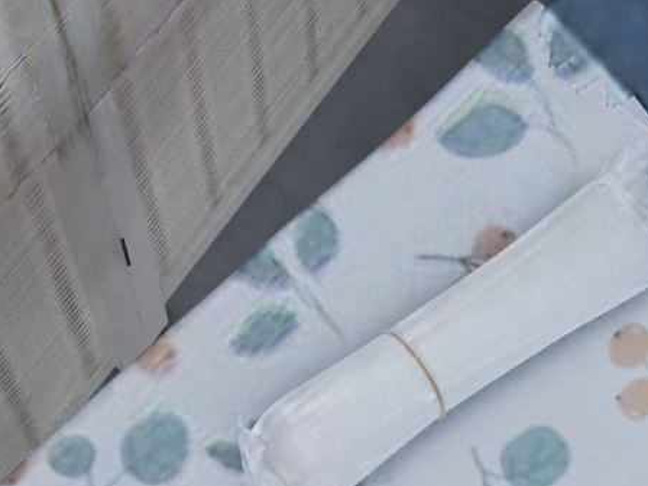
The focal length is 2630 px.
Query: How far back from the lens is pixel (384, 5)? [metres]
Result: Approx. 2.08 meters.
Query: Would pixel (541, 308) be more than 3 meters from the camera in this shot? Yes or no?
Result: No.
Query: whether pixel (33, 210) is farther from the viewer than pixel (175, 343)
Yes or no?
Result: Yes.
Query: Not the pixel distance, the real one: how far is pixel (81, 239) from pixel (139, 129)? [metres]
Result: Approx. 0.08 meters.
